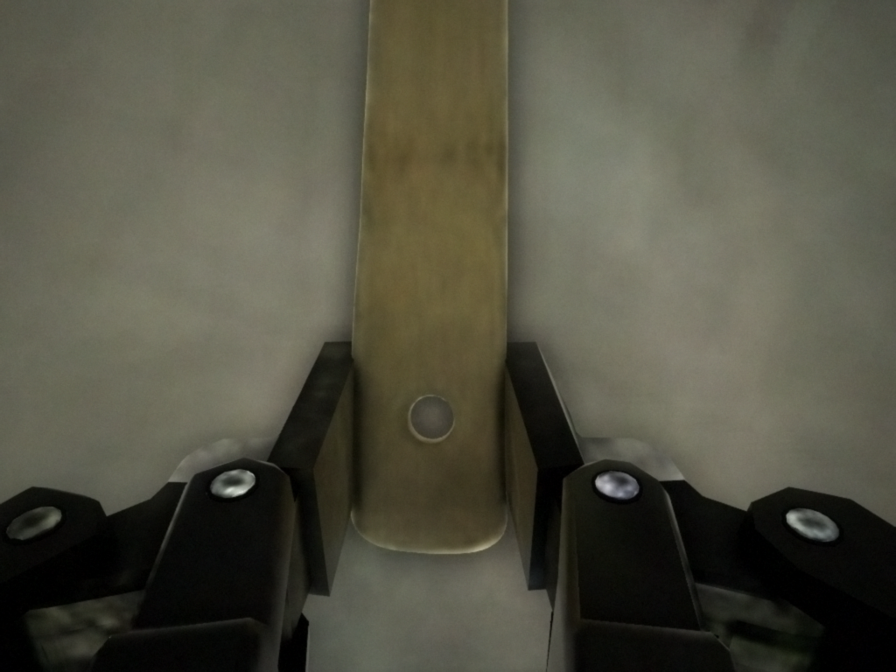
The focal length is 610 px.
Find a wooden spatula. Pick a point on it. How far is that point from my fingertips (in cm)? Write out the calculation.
Where the fingertips would meet: pixel (430, 392), depth ~ 11.4 cm
Wooden spatula: pixel (428, 314), depth ~ 10.1 cm
Ahead = object depth - fingertip depth = 10.1 - 11.4 = -1.3 cm
Right of the fingertips ~ 0.0 cm
Down from the fingertips ~ -1.4 cm
Total distance = sqrt(ahead**2 + right**2 + down**2) = sqrt((-1.3)**2 + 0.0**2 + (-1.4)**2) = 1.9 cm
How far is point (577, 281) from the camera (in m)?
0.132
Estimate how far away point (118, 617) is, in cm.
6.3
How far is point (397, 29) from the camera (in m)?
0.104
